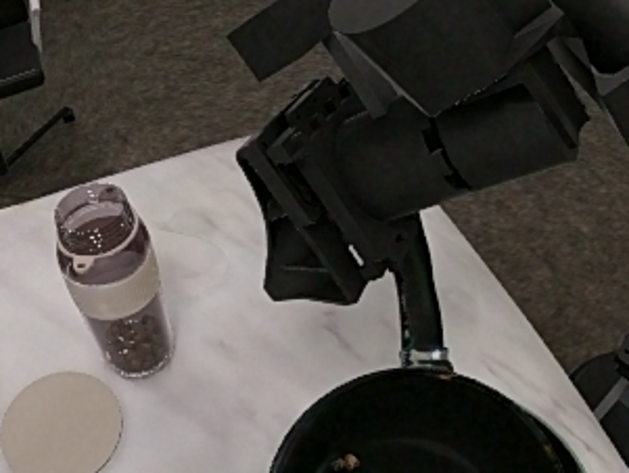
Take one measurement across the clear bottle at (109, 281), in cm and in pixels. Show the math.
True size: about 7.8 cm
Edge pixels: (69, 292), (158, 268)
Size in pixels = sqrt((158 - 69)^2 + (292 - 268)^2) = 92 px
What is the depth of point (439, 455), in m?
0.43
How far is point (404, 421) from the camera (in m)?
0.44
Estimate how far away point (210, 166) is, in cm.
78.4
